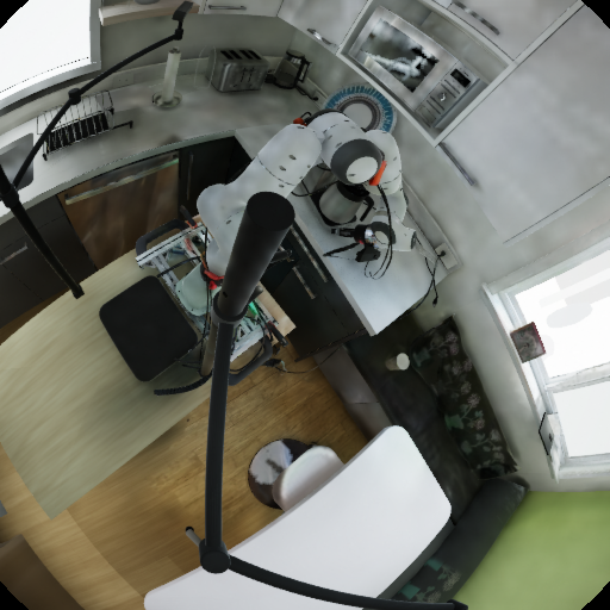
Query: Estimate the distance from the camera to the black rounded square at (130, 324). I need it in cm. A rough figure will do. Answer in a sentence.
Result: The camera sees the black rounded square at (130, 324) at a depth of 79 cm.
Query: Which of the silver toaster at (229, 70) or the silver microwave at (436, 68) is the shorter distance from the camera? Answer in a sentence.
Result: From the camera's viewpoint, the closer of the silver toaster at (229, 70) and the silver microwave at (436, 68) is the silver microwave.
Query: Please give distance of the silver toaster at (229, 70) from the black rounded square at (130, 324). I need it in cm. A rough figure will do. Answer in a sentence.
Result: The silver toaster at (229, 70) and the black rounded square at (130, 324) sit about 133 cm from each other.
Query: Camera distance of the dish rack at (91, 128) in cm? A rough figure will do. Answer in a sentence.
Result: In camera coordinates, the dish rack at (91, 128) has a depth of 83 cm.
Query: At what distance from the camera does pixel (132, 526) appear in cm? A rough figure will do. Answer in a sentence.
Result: The picture puts pixel (132, 526) at a depth of 111 cm.
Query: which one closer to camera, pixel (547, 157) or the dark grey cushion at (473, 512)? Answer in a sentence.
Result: Between pixel (547, 157) and the dark grey cushion at (473, 512), the lens is nearest to pixel (547, 157).
